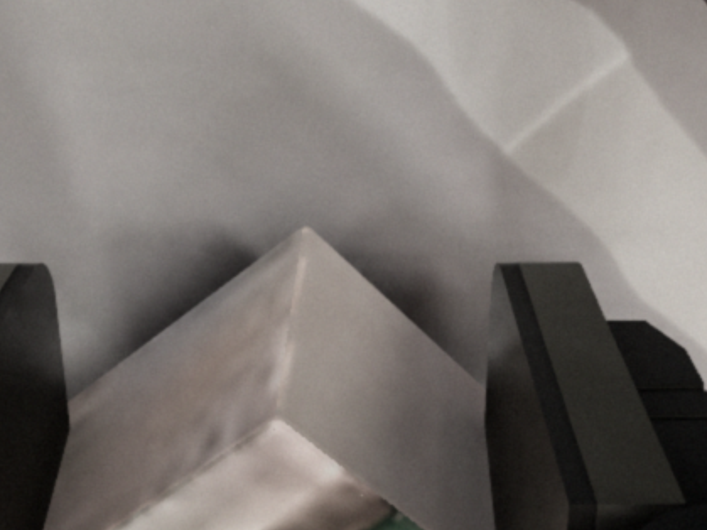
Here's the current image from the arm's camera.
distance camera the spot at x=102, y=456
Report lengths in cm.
approximately 10 centimetres
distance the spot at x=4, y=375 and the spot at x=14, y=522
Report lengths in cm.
approximately 1 centimetre
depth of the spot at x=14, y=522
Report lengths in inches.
approximately 4 inches
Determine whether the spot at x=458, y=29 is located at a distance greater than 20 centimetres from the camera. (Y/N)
N
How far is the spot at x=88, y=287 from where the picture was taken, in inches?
approximately 5 inches
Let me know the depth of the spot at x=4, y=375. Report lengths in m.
approximately 0.09 metres
